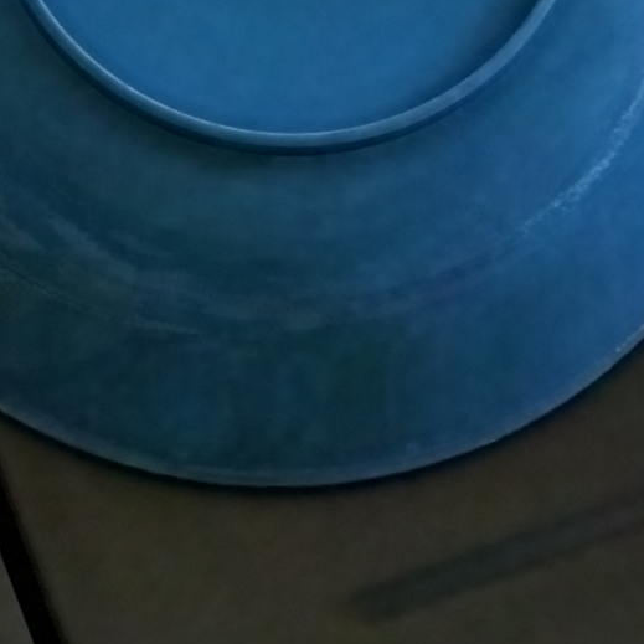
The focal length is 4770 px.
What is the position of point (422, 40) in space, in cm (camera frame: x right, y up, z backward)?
(1.1, 3.0, -51.2)

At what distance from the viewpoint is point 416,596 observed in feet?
1.746

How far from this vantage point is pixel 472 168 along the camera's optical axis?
50.9 cm

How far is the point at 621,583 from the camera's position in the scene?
53.4cm

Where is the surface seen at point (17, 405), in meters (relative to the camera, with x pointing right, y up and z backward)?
(-0.034, -0.009, -0.534)

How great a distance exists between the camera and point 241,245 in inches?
19.95

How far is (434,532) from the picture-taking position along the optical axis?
53.5 cm

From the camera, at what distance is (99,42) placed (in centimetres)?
50.9

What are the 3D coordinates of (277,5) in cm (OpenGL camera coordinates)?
(-0.5, 3.4, -51.2)

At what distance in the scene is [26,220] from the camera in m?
0.510

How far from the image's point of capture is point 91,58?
506 millimetres

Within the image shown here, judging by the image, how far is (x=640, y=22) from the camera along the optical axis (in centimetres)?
51.7
